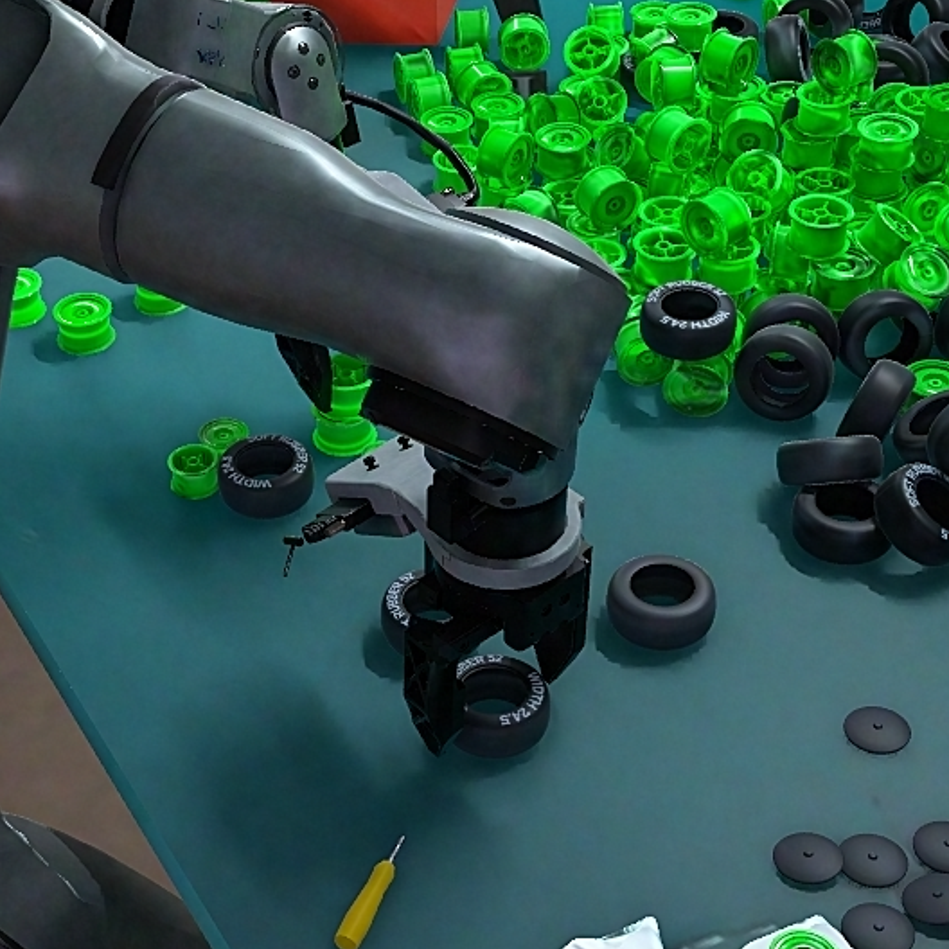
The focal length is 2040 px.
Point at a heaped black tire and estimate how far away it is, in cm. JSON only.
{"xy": [809, 531], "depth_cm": 97.1}
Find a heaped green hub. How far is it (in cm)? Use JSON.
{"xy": [617, 205], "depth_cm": 117.4}
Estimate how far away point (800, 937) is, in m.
0.78
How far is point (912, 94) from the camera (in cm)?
121.6
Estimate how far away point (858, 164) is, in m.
1.18
